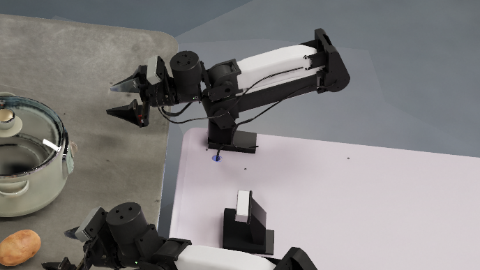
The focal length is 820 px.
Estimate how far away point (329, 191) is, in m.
1.82
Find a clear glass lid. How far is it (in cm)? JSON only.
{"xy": [3, 145], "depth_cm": 162.2}
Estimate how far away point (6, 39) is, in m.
2.10
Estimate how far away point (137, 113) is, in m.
1.74
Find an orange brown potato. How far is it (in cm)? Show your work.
Position in the image: (15, 243)
Opposite edges: (11, 234), (24, 261)
Size in the image = sqrt((24 - 11)^2 + (261 - 234)^2) = 30 px
True size: about 5.9 cm
Depth = focal length * true size / size in the image = 820 * 5.9 / 30 = 161.3 cm
